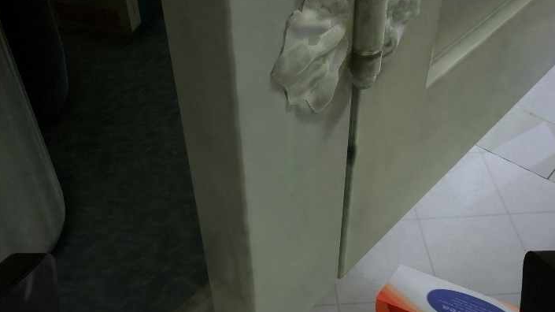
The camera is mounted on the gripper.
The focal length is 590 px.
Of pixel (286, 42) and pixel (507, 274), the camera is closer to pixel (286, 42).
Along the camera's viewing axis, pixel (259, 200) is 15.7 cm out.
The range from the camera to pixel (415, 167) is 23.9 cm.
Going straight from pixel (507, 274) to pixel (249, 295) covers 53.4 cm.
